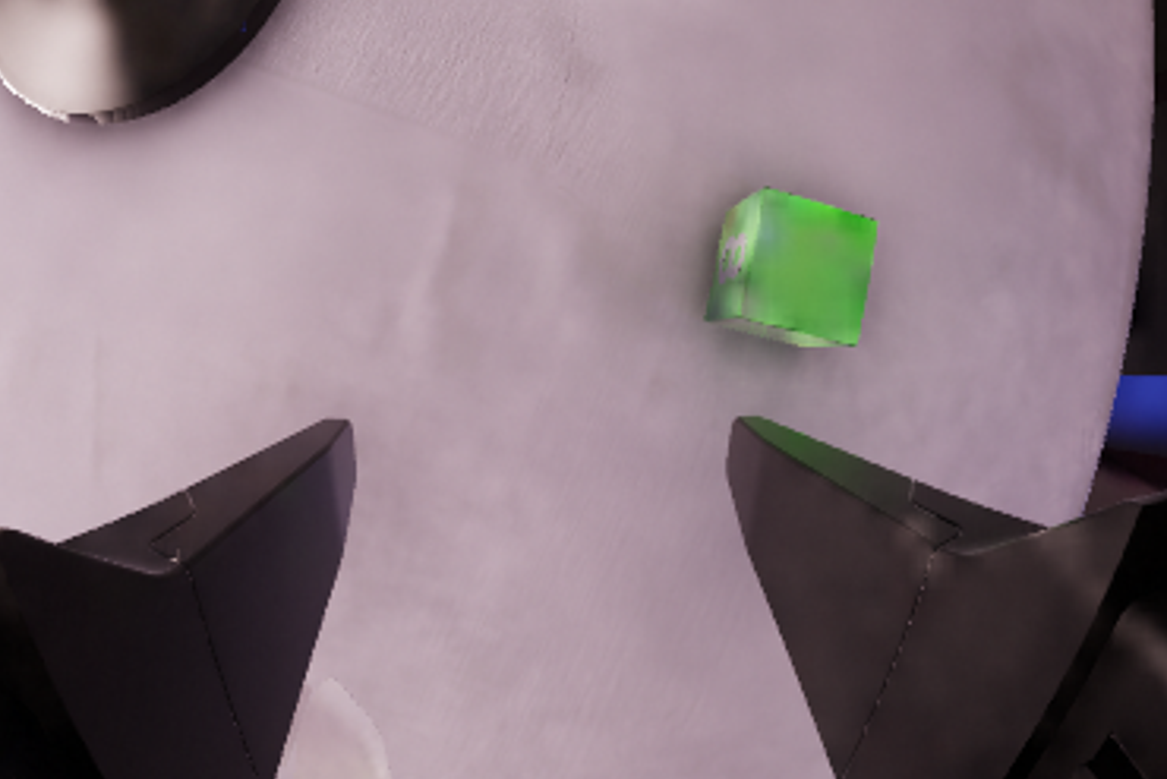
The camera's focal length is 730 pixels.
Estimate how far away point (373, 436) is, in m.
0.16
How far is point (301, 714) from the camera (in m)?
0.15
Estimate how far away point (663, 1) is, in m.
0.17
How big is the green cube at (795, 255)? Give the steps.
Physical span ≈ 3.0 cm
Edges: (778, 340), (808, 198)
Span in the image = √((808 - 778)² + (340 - 198)²) = 145 px
